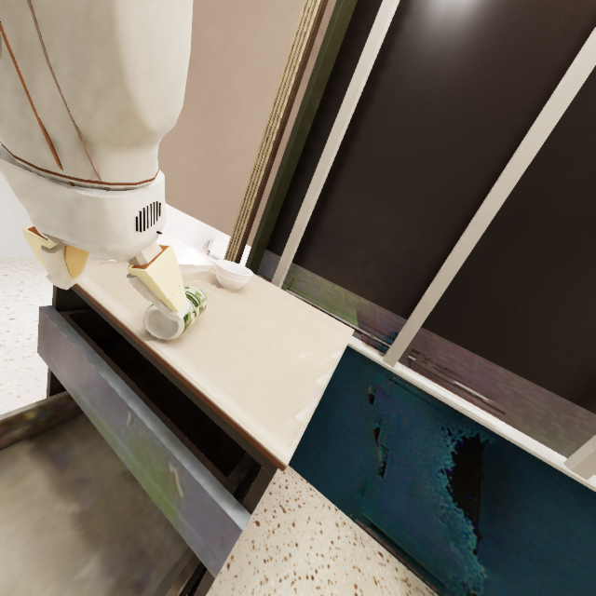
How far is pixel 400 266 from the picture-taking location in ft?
2.74

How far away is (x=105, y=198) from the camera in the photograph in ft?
0.44

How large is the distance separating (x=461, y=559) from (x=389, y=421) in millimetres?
580

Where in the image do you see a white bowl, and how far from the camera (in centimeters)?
(227, 275), 60.7 centimeters

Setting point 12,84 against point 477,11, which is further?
point 477,11

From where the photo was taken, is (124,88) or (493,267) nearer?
(124,88)

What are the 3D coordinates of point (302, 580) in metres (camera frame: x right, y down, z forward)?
(0.015, 1.028, 0.727)

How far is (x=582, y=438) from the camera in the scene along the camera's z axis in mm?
682

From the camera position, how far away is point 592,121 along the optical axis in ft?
1.96

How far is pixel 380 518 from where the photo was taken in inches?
35.45

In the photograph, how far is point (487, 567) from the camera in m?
0.76

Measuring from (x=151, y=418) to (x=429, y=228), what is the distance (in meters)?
1.00

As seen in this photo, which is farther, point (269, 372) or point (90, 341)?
point (90, 341)

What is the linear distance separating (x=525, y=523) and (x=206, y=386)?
1.21m

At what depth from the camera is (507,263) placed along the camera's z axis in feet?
2.31

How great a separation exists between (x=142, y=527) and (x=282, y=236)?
1045mm

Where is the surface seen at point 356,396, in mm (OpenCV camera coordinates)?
(256, 433, 880)

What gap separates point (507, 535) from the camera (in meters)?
0.72
